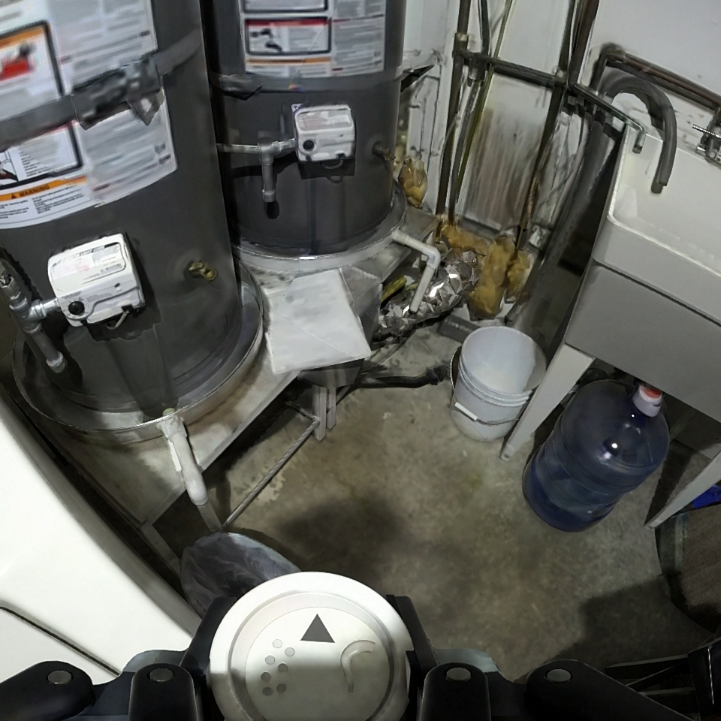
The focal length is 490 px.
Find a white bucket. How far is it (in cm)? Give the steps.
Position in the image: (496, 354)
Edges: (459, 429), (519, 331)
Apparent span = sqrt((519 - 459)**2 + (429 - 331)**2) = 115 px
Actual span ~ 33.2 cm
Depth = focal length * actual span / apparent span = 490 * 33.2 / 115 = 141.5 cm
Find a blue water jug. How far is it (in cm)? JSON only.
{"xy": [615, 427], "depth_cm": 91.5}
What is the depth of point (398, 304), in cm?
141.6
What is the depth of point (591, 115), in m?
0.917
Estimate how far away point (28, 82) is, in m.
0.449
